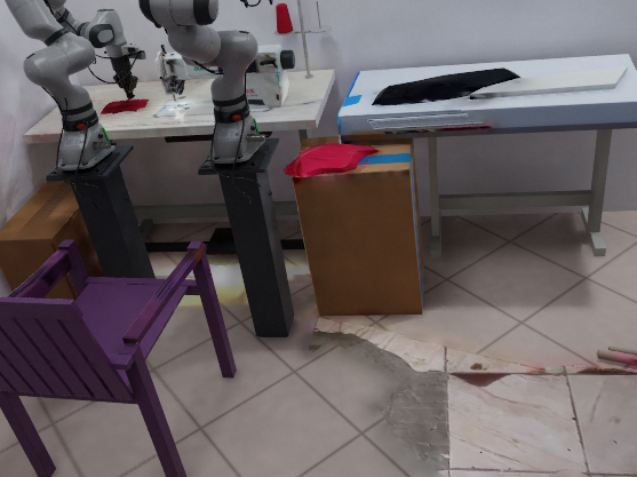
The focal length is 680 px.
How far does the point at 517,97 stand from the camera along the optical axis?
249.9 cm

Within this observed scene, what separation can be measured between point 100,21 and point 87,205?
73.6 cm

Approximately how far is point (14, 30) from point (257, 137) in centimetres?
124.2

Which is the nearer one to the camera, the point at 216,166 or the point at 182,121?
the point at 216,166

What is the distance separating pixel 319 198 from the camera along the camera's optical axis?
8.095 ft

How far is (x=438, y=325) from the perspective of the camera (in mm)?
2644

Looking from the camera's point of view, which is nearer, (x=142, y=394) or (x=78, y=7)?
(x=142, y=394)

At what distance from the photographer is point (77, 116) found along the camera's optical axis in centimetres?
234.8

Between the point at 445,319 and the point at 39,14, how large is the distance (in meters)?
1.817

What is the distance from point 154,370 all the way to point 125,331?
526mm

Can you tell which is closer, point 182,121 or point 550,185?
point 182,121

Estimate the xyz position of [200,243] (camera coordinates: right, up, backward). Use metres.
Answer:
(-0.391, -0.015, -2.251)

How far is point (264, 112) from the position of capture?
104.66 inches

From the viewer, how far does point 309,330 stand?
8.926 feet

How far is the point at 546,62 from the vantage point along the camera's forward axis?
2.766 m

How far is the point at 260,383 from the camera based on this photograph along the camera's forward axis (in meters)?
2.500

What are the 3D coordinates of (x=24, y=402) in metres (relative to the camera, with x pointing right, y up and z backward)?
(-1.117, -0.622, -2.580)
